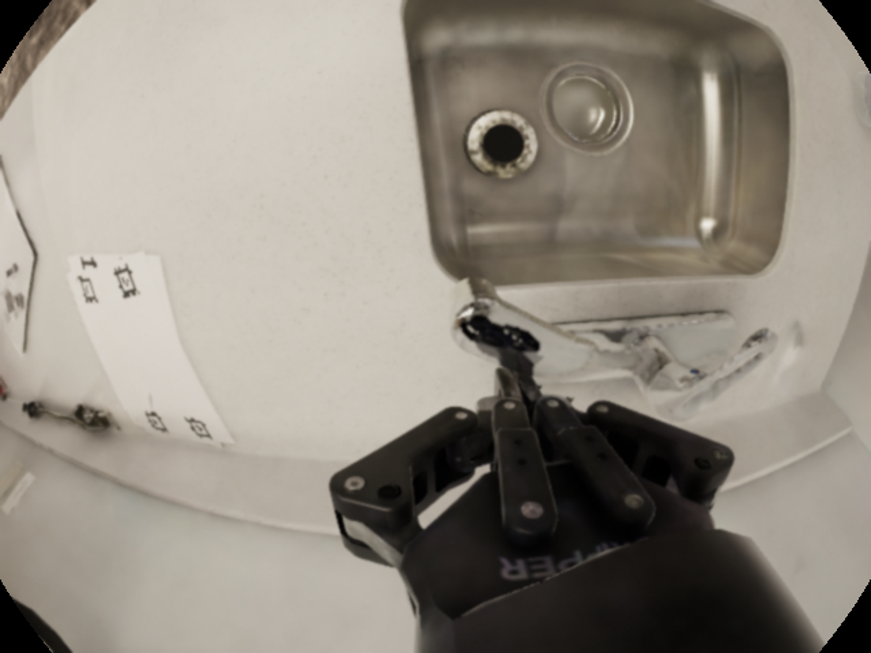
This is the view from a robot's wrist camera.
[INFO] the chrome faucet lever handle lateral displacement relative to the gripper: Right 12.8 cm
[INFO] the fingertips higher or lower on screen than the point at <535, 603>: Higher
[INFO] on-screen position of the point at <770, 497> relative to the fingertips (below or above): Below
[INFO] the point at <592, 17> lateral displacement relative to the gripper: Right 12.7 cm
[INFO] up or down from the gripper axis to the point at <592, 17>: Up
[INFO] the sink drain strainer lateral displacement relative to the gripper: Right 3.9 cm
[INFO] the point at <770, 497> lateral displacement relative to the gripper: Right 35.5 cm
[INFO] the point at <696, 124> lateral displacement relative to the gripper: Right 29.1 cm
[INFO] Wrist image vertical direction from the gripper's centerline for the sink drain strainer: Up
